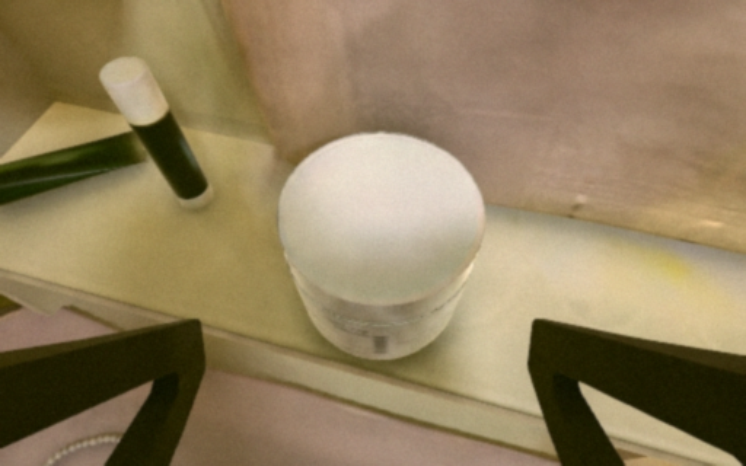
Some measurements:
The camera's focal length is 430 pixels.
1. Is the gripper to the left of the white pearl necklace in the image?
No
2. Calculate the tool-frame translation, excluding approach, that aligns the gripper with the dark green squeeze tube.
Left 14.1 centimeters / up 2.8 centimeters
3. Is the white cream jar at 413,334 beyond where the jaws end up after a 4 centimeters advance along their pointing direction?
No
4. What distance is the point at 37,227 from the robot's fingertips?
17.5 centimeters
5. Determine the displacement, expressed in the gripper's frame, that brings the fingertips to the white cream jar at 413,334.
Right 1.4 centimeters / down 1.2 centimeters / forward 2.5 centimeters
